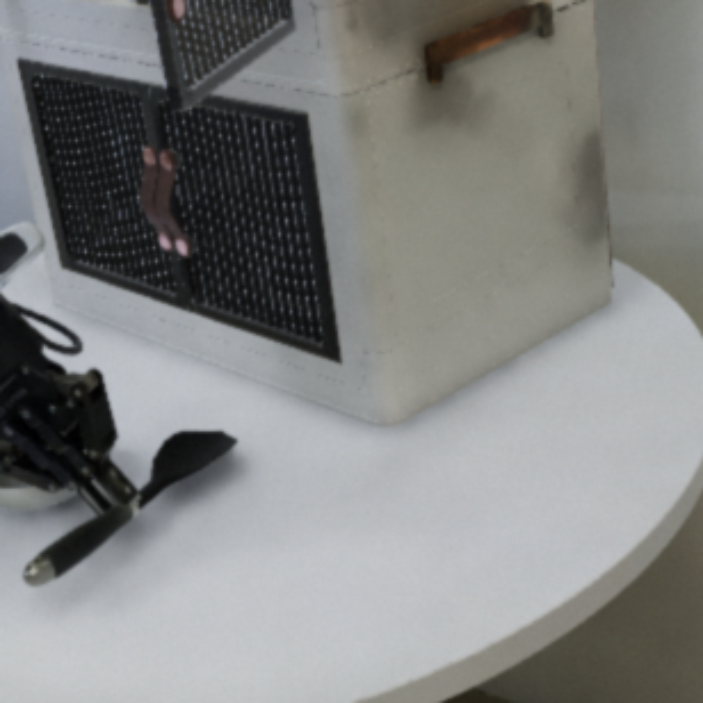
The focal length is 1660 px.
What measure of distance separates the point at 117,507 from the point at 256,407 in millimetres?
226

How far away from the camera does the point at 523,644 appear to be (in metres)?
1.044

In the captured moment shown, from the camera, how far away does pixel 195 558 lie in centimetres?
115.9

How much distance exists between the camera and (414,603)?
1.076 meters

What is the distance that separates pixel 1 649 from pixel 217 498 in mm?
214

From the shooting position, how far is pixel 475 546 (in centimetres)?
112.8

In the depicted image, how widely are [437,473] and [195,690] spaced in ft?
0.933

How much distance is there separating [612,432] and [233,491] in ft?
0.935

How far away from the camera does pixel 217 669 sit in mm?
1036

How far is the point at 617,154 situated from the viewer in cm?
154.7

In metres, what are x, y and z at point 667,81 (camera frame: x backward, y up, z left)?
(-1.483, 0.239, -0.279)

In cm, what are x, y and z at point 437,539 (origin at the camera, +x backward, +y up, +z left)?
(-114.2, -12.9, -5.8)

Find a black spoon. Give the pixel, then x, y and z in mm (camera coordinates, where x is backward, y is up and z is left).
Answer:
(183, 453), at (-1249, -77, 127)

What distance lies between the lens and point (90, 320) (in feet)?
5.144

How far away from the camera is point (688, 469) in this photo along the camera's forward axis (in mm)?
1185
